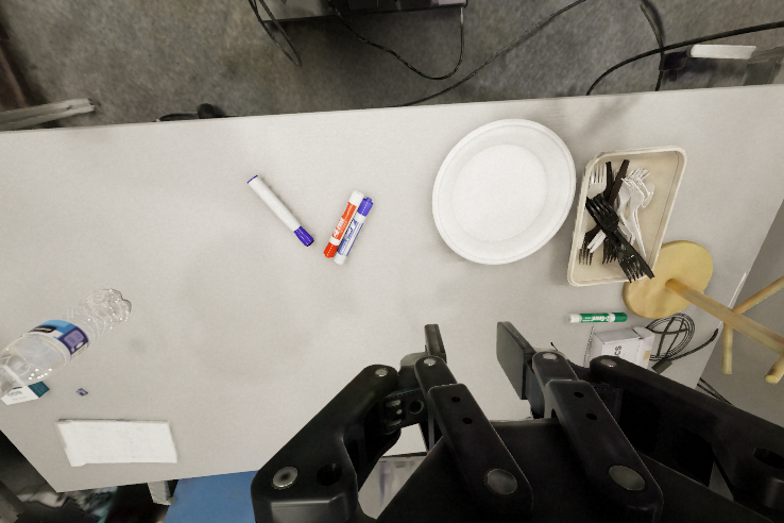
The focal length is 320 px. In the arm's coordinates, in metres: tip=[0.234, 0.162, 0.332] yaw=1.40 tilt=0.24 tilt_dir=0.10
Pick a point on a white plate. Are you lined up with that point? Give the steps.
White plate: at (525, 178)
Going straight down, the gripper lands at: (407, 190)
Offset right in the picture ≈ 0.190 m
Offset up in the picture ≈ 0.007 m
Picture right, in the arm's axes = (cos(yaw), sin(yaw)) = (cos(1.40), sin(1.40)) = (0.170, 0.985)
Picture up, in the arm's axes = (-sin(yaw), cos(yaw)) = (-0.985, 0.170)
Move = offset right × picture right + offset up × picture up = 0.190 × (0.170, 0.985) + 0.007 × (-0.985, 0.170) = (0.025, 0.188) m
New position = tip + move = (0.234, 0.162) + (0.025, 0.188) = (0.259, 0.350) m
Distance to move = √(0.025² + 0.188²) = 0.190 m
Lined up (within 0.02 m)? 0.190 ≥ 0.02, so no
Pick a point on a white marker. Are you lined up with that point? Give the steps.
White marker: at (267, 195)
Going straight down, the gripper lands at: (407, 190)
Offset right in the picture ≈ -0.211 m
Offset up in the picture ≈ 0.010 m
Picture right, in the arm's axes = (cos(yaw), sin(yaw)) = (cos(1.40), sin(1.40)) = (0.170, 0.985)
Picture up, in the arm's axes = (-sin(yaw), cos(yaw)) = (-0.985, 0.170)
Move = offset right × picture right + offset up × picture up = -0.211 × (0.170, 0.985) + 0.010 × (-0.985, 0.170) = (-0.046, -0.206) m
New position = tip + move = (0.234, 0.162) + (-0.046, -0.206) = (0.188, -0.044) m
Distance to move = √((-0.046)² + (-0.206)²) = 0.211 m
Lined up (within 0.02 m)? 0.211 ≥ 0.02, so no
